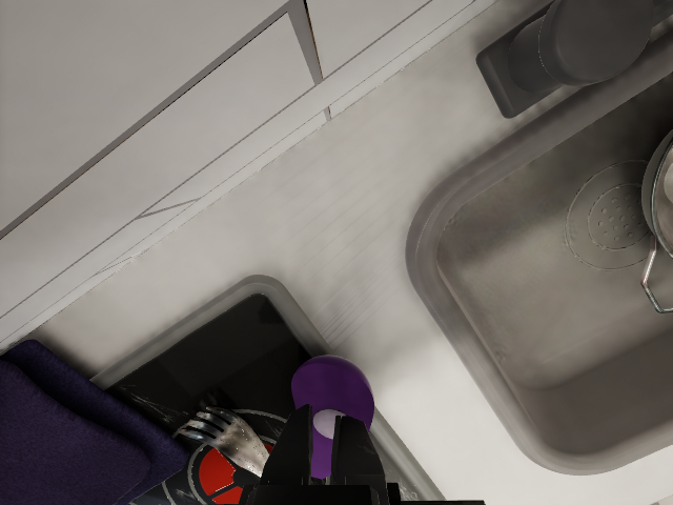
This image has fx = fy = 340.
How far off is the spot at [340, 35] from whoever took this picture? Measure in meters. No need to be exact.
approximately 0.05 m
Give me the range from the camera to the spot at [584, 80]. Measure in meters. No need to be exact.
approximately 0.10 m
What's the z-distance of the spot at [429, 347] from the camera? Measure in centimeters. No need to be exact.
approximately 17 cm
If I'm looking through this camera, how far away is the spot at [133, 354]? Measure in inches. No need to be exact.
approximately 6 in
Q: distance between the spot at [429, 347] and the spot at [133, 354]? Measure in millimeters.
approximately 144 mm
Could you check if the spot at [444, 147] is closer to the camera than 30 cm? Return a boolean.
true
